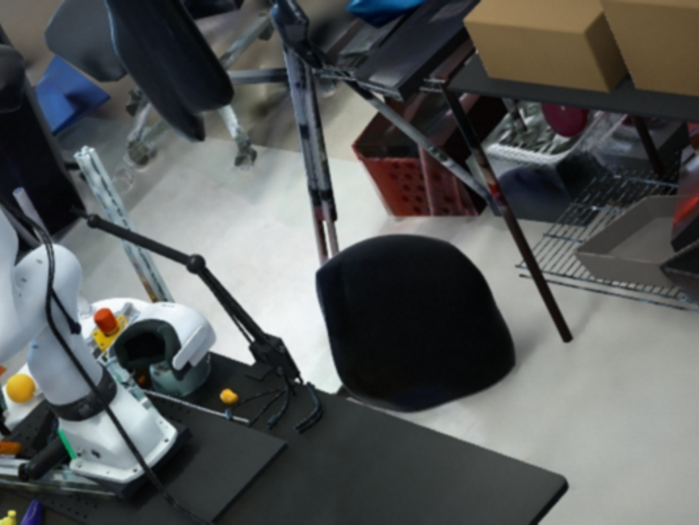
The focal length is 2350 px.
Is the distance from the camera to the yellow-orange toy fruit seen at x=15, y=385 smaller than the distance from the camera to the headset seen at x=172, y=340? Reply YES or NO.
NO
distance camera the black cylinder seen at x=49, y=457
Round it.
I'd estimate 4.3 m.
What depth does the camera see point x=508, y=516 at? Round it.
It's 3.8 m away.
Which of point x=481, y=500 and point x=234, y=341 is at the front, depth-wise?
The nearer one is point x=481, y=500.
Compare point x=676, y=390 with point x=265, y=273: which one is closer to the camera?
Point x=676, y=390, it seems.
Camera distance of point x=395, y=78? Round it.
That's 4.9 m.
